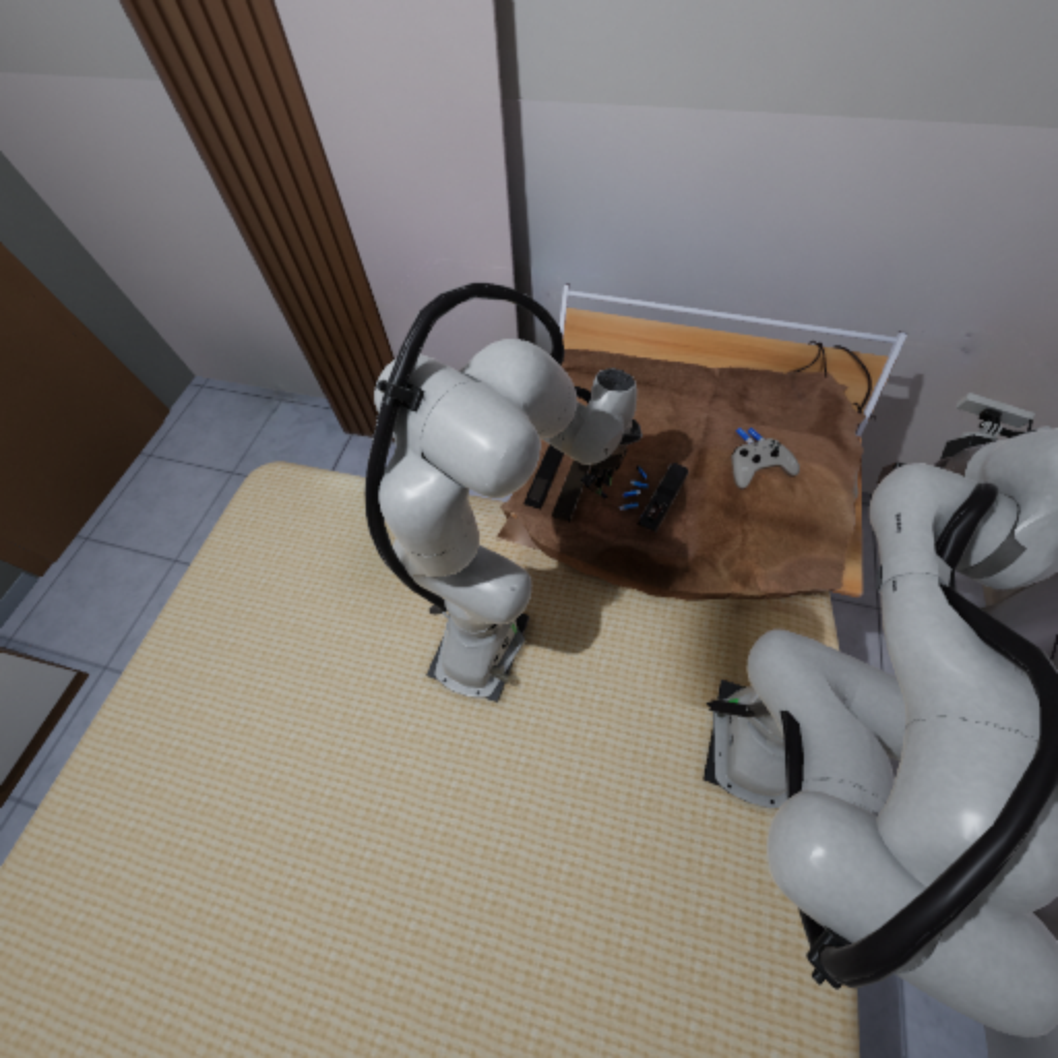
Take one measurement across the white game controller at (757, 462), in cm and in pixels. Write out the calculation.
True size ~ 14.7 cm
Edges: (733, 469), (793, 454)
Size in pixels = sqrt((793 - 733)**2 + (469 - 454)**2) = 62 px
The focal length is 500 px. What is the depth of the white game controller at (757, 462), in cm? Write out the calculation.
Distance from the camera = focal length * true size / size in pixels = 500 * 14.7 / 62 = 118.5 cm
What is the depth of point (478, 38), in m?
1.04
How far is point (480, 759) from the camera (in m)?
1.03
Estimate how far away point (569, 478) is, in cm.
124.2
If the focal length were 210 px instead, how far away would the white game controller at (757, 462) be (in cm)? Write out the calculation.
Distance from the camera = focal length * true size / size in pixels = 210 * 14.7 / 62 = 49.8 cm
